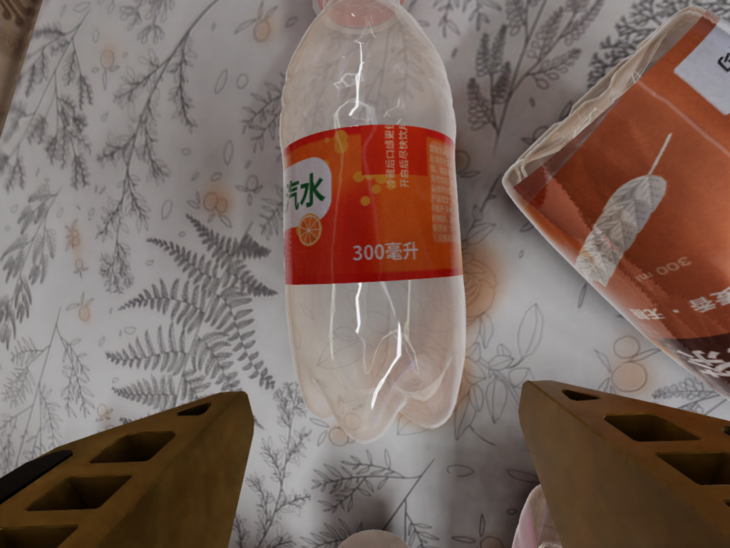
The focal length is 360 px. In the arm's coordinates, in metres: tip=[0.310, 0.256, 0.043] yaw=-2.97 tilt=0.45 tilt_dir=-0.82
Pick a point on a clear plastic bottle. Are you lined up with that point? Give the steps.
Clear plastic bottle: at (368, 91)
Where the gripper would land: (391, 392)
Offset right in the picture ≈ -0.004 m
Offset up in the picture ≈ 0.079 m
Picture right, in the arm's axes = (cos(yaw), sin(yaw)) = (cos(-2.97), sin(-2.97)) = (-0.985, -0.171)
Picture up, in the arm's axes = (-sin(yaw), cos(yaw)) = (0.171, -0.985)
Move = offset right × picture right + offset up × picture up = -0.004 × (-0.985, -0.171) + 0.079 × (0.171, -0.985) = (0.017, -0.077) m
Goal = tip + move = (0.310, 0.256) + (0.017, -0.077) = (0.327, 0.179) m
Length of the move = √(0.017² + (-0.077)²) = 0.079 m
Lined up (within 0.02 m)? 0.079 ≥ 0.02, so no
